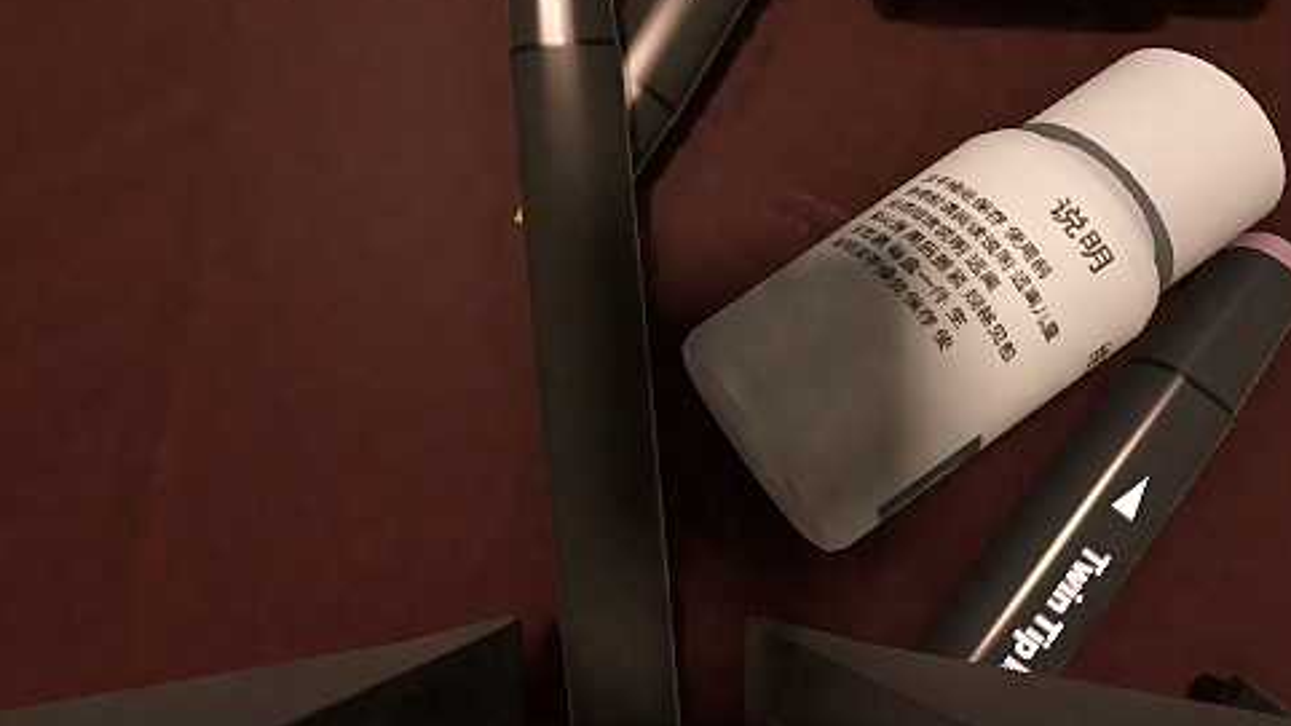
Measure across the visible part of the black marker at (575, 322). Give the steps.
Physical size: about 1.5 cm
Edge pixels: (530, 326), (645, 316)
Size in the image = sqrt((645 - 530)^2 + (326 - 316)^2) = 115 px
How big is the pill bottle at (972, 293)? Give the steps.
Physical size: about 7.9 cm
Edge pixels: (742, 458), (1250, 95)
Size in the image = sqrt((1250 - 742)^2 + (458 - 95)^2) = 624 px
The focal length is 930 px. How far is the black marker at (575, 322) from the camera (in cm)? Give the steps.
Depth = focal length * physical size / size in the image = 930 * 1.5 / 115 = 12.1 cm
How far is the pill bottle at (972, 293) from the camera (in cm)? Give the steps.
Depth = focal length * physical size / size in the image = 930 * 7.9 / 624 = 11.8 cm
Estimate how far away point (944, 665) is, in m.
0.07
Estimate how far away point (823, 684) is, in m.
0.07
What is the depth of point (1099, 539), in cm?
12.7
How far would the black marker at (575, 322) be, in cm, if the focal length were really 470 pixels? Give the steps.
Depth = focal length * physical size / size in the image = 470 * 1.5 / 115 = 6.1 cm
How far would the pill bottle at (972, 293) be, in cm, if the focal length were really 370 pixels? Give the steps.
Depth = focal length * physical size / size in the image = 370 * 7.9 / 624 = 4.7 cm
